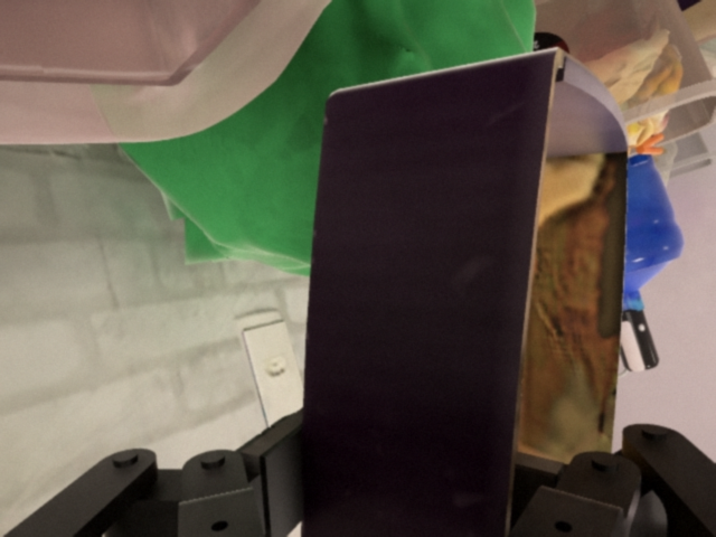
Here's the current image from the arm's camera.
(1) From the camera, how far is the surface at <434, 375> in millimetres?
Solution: 102 millimetres
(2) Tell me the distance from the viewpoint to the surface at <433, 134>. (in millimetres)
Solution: 103 millimetres
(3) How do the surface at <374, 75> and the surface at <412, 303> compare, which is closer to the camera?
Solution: the surface at <412, 303>
